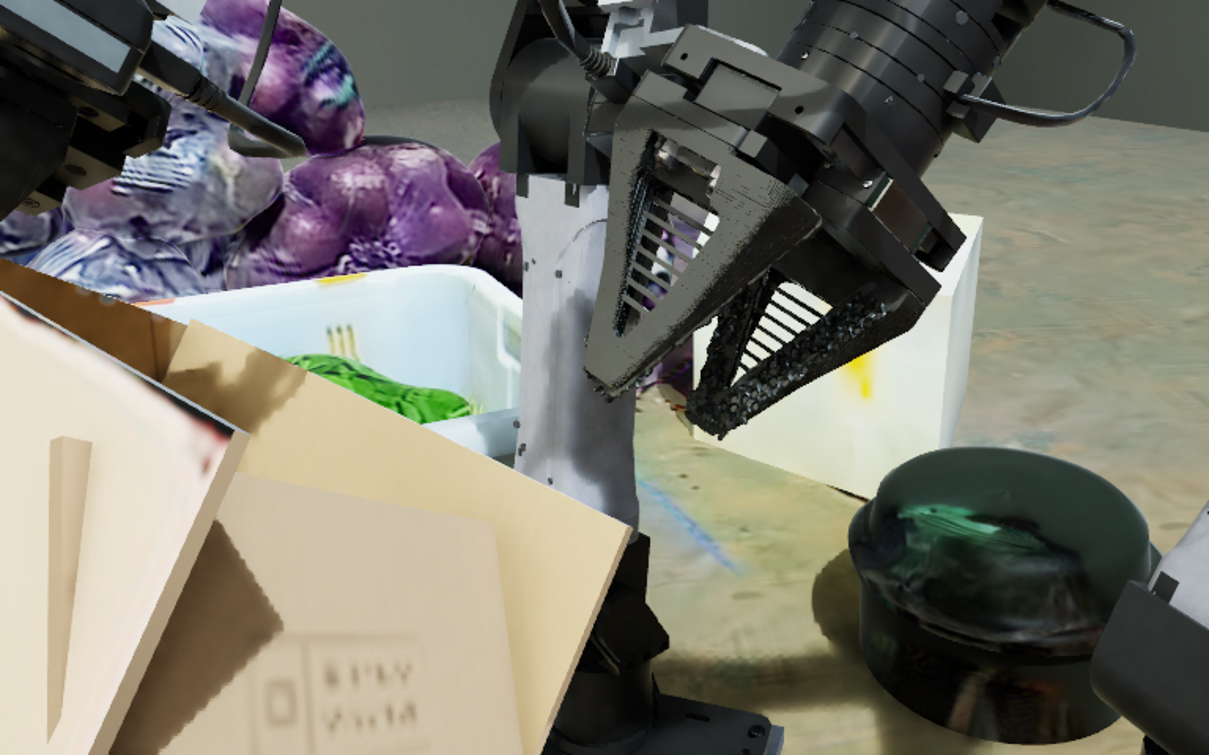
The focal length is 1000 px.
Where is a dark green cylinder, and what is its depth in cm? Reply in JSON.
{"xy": [964, 562], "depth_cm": 86.6}
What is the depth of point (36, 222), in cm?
107.4
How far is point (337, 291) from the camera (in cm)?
108.2
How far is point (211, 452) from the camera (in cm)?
14.8
